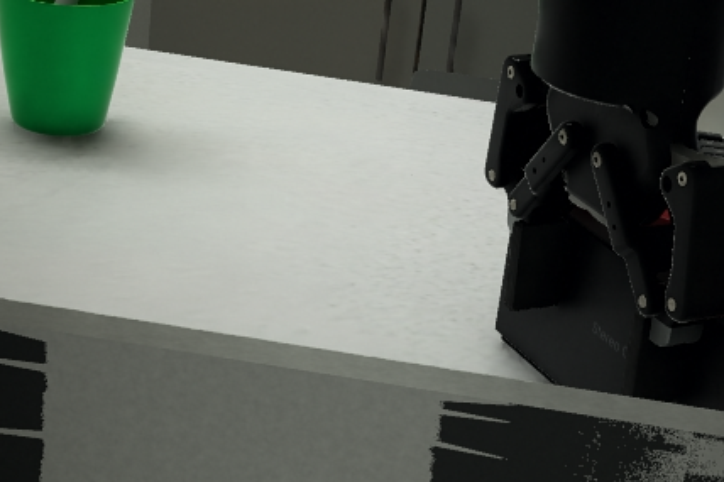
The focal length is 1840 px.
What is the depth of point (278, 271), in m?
0.886
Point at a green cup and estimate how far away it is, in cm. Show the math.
Position in the image: (36, 36)
Edges: (3, 68), (117, 68)
Span in the image = 117 - 3 = 114 px
True span ≈ 6.2 cm
Depth = focal length * true span / span in the image = 1840 * 6.2 / 114 = 100.1 cm
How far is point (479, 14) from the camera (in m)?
2.643
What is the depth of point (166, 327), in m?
0.571
